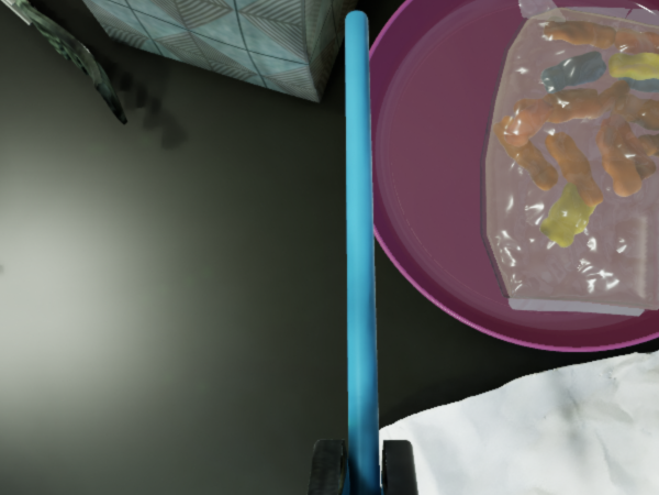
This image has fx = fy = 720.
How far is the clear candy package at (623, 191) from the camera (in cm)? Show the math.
Real span ≈ 13.9 cm
Edge pixels: (623, 7), (623, 314)
Span in the image = 314 − 7 = 307 px
Depth = focal length × real span / span in the image = 720 × 13.9 / 307 = 32.6 cm
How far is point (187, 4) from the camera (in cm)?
27.4
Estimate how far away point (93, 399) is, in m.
0.32
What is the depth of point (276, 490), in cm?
30.7
